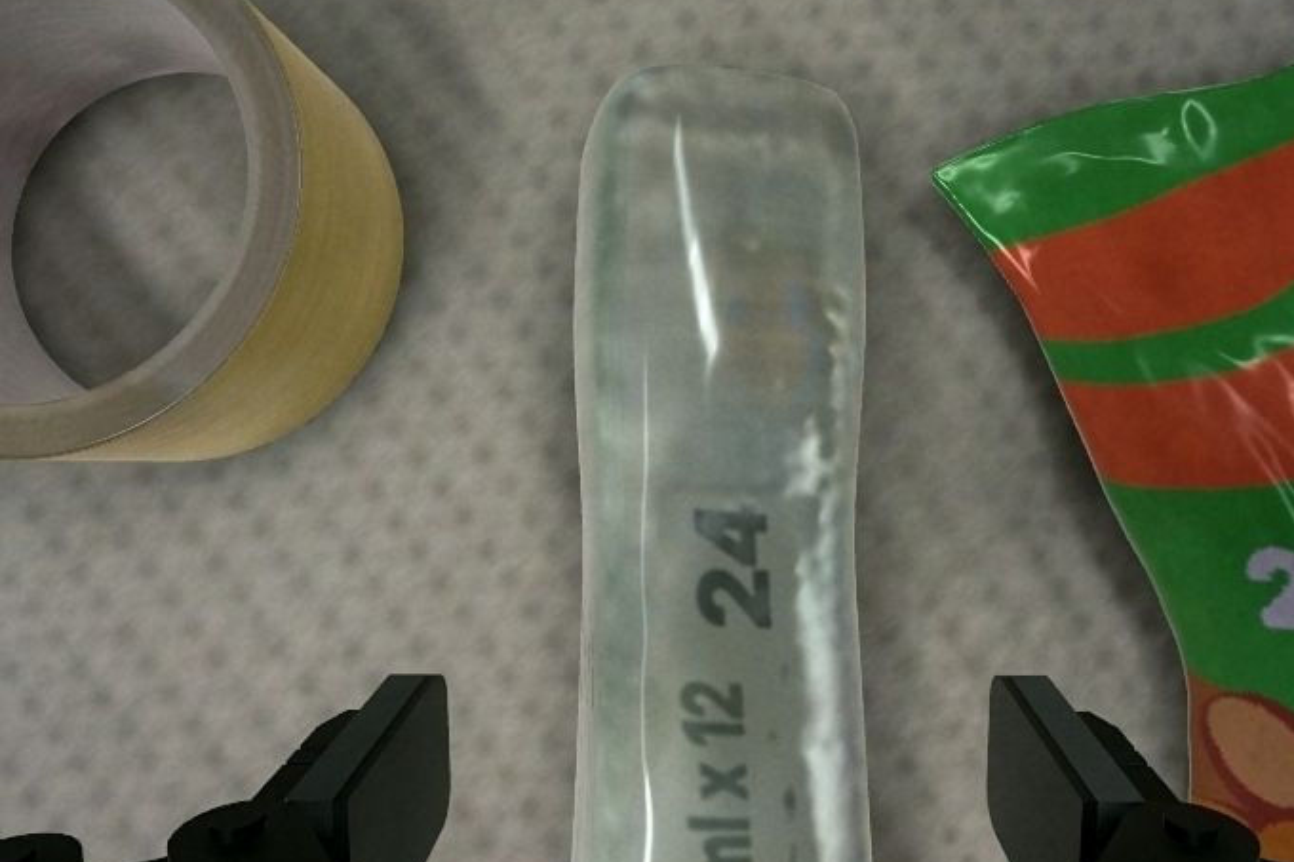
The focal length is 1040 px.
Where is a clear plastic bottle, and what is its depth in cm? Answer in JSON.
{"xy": [682, 695], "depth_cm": 15.7}
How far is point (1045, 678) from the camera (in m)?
0.14
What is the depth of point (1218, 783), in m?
0.19
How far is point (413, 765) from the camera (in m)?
0.13
